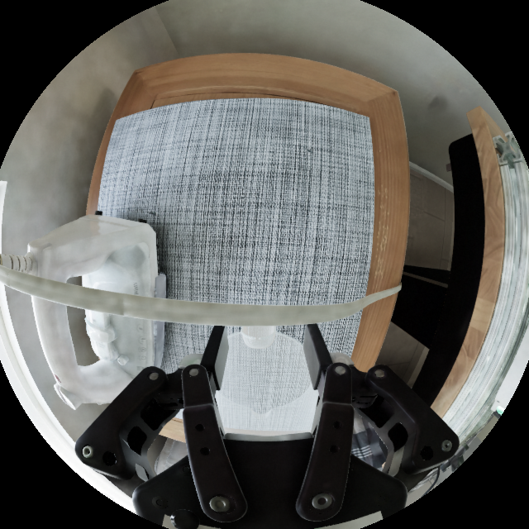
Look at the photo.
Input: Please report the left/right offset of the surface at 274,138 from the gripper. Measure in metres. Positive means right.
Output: 0.009
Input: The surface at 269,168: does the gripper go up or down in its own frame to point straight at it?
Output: up
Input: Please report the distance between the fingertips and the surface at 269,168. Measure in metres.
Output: 0.150
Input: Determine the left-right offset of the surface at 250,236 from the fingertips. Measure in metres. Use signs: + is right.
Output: -0.015
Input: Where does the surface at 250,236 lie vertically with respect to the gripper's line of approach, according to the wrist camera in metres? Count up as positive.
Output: 0.049
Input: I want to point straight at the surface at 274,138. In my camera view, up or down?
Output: up
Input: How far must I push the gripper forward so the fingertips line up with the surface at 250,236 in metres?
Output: 0.082
